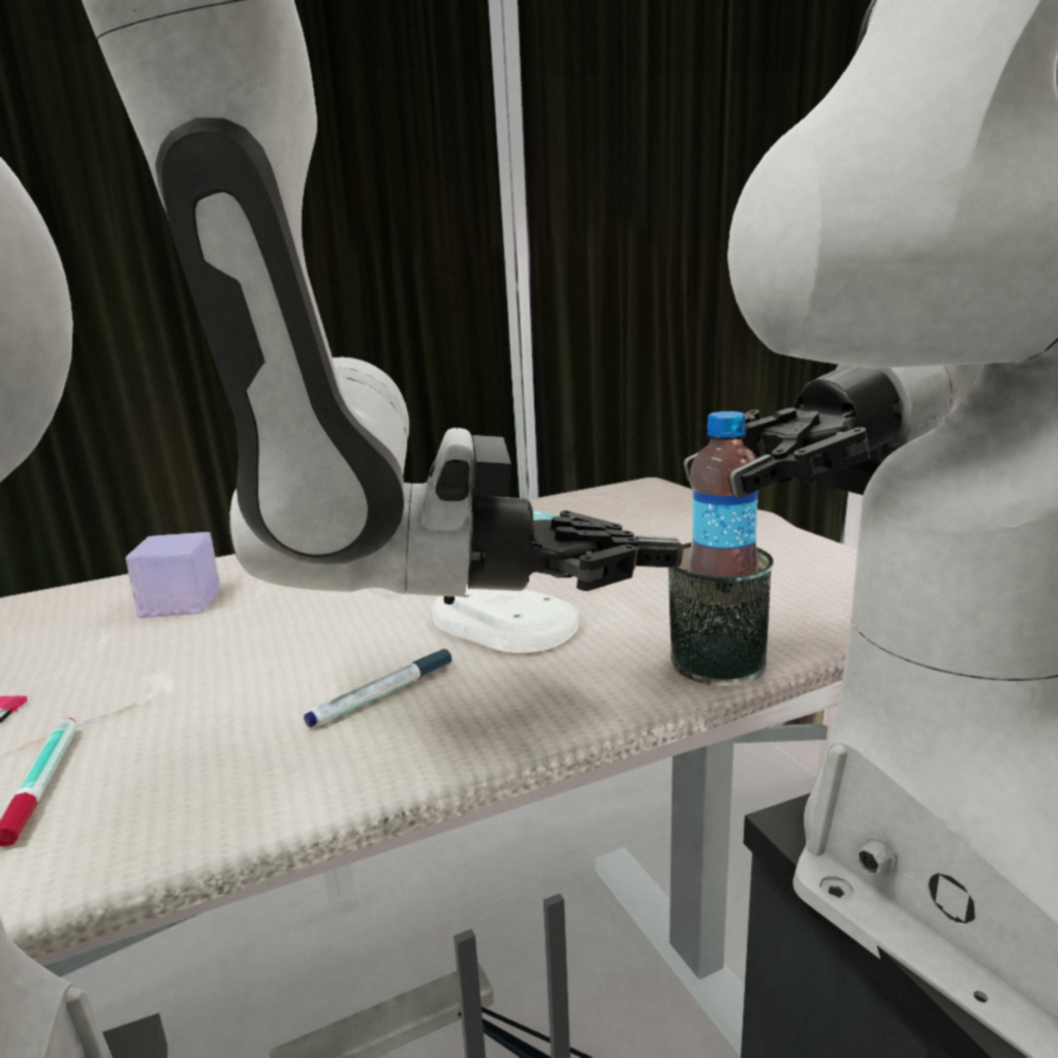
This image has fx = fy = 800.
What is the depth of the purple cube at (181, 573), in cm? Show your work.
Actual size ≈ 9.5 cm
Endpoints: (129, 578), (217, 571)
Apparent size = √((217 - 129)² + (578 - 571)²) = 88 px
Depth = focal length · actual size / apparent size = 800 · 9.5 / 88 = 86.4 cm
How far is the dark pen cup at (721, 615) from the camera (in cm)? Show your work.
Actual size ≈ 8.2 cm
Endpoints: (669, 612), (768, 618)
Apparent size = √((768 - 669)² + (618 - 612)²) = 99 px
Depth = focal length · actual size / apparent size = 800 · 8.2 / 99 = 66.3 cm
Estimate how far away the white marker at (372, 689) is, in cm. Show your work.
Actual size ≈ 10.7 cm
Endpoints: (304, 722), (419, 668)
Apparent size = √((419 - 304)² + (722 - 668)²) = 127 px
Depth = focal length · actual size / apparent size = 800 · 10.7 / 127 = 67.4 cm
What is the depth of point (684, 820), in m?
1.148
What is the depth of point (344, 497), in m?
0.469
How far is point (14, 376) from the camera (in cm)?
18.1
